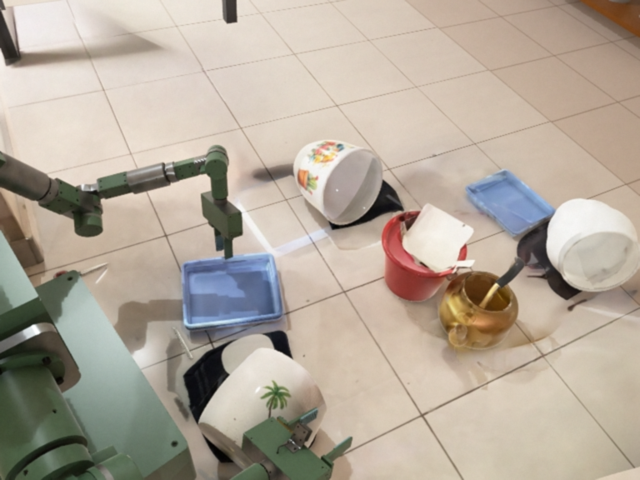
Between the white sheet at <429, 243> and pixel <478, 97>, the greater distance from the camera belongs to pixel <478, 97>.
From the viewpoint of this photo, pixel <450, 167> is 6 feet away.
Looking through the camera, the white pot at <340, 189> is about 6 feet away.
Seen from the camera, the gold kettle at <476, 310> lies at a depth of 4 feet.
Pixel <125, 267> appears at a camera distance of 5 feet.
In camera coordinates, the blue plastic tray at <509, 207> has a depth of 6 feet.
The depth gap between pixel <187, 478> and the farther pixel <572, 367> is 1 foot.
